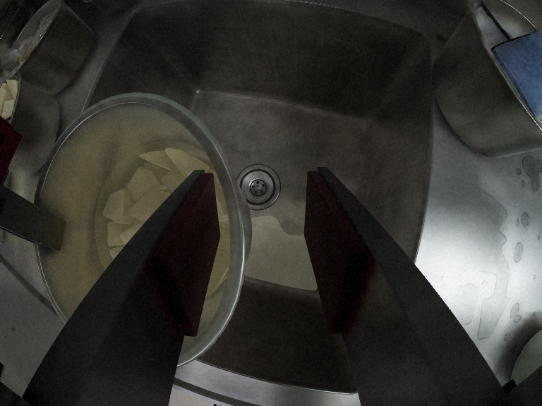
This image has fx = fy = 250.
**Question:** Let me know the depth of the pale yellow chunk at pixel x=118, y=206. In cm, please. Spell it out.
**Answer:** eighteen centimetres

**Question:** camera to the point at x=275, y=70 distance pls
In cm, please. Spell it out.
**Answer:** forty-nine centimetres

**Question:** I'm trying to figure out if the point at x=233, y=218 or the drain strainer at pixel x=257, y=192 is closer to the camera. Which?
**Answer:** the point at x=233, y=218

